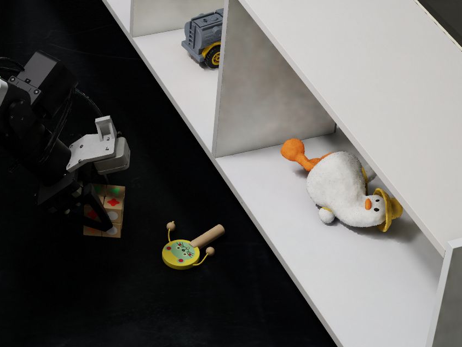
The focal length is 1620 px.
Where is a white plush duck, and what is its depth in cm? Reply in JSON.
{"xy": [344, 183], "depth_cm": 207.0}
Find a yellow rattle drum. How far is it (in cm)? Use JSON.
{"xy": [174, 255], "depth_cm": 215.1}
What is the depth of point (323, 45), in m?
1.910
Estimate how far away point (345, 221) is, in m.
2.076
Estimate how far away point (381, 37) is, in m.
1.931
